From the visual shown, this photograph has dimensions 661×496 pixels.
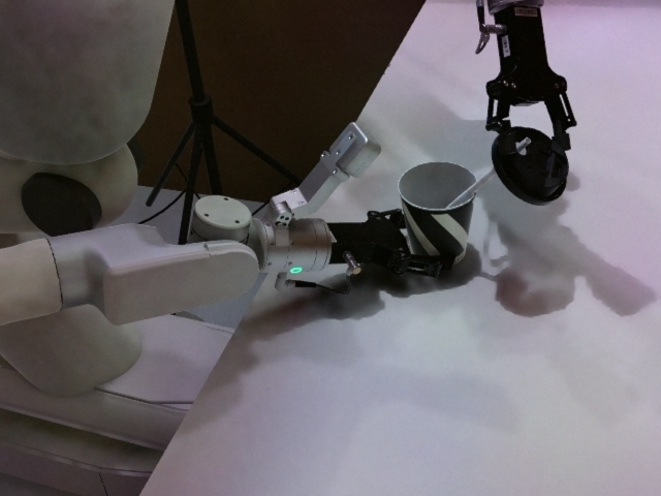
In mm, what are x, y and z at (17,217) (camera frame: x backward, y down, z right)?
(-1327, -40, -414)

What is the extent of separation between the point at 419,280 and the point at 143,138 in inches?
52.83

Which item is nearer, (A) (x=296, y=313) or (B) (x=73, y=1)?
(B) (x=73, y=1)

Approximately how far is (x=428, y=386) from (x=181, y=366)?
64.4 cm

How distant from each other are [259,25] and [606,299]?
1.16 metres

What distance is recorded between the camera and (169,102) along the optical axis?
2227mm

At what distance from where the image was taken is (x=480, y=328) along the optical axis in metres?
1.06

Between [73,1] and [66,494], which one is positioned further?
[66,494]

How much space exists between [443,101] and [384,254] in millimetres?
362

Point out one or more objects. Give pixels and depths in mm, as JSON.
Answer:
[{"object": "long thin white tube", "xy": [475, 186], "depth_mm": 1073}]

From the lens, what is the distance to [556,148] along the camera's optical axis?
3.418 ft

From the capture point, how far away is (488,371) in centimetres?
101.5

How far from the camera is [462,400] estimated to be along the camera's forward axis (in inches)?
38.94

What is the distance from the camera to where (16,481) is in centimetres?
163.1

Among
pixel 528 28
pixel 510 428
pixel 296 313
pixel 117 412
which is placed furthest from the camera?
pixel 117 412

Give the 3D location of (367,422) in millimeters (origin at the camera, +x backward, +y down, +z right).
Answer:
(-977, 169, 36)

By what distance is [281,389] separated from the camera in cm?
101.8

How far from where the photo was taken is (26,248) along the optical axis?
94.2cm
